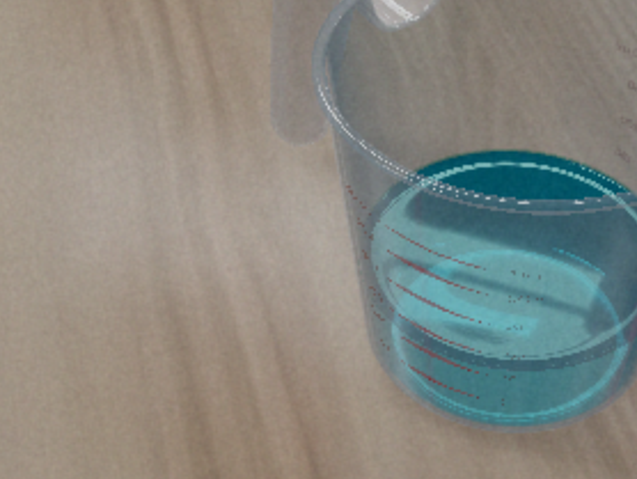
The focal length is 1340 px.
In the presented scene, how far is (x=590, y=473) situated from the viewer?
31.4cm

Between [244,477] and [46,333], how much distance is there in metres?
0.071

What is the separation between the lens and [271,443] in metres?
0.324

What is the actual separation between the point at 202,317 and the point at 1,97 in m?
0.118

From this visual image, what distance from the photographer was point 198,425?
1.078 ft

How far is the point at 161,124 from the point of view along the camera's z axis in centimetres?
41.3

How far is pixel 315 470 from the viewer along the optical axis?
0.317 metres

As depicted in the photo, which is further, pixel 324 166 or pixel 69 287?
pixel 324 166

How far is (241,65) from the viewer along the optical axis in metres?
0.433

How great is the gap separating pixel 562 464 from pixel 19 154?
18.9 centimetres

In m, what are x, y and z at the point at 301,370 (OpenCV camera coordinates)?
(-0.004, 0.033, 0.340)

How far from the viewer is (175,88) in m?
0.426

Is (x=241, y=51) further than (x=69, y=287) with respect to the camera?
Yes

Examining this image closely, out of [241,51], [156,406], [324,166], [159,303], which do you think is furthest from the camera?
[241,51]

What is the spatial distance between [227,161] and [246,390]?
8.8 cm

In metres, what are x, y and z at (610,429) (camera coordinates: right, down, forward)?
(0.071, 0.046, 0.323)

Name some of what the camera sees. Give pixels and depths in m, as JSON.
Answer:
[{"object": "clear measuring cup", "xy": [612, 108], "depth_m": 0.334}]

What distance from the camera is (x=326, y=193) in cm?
38.8
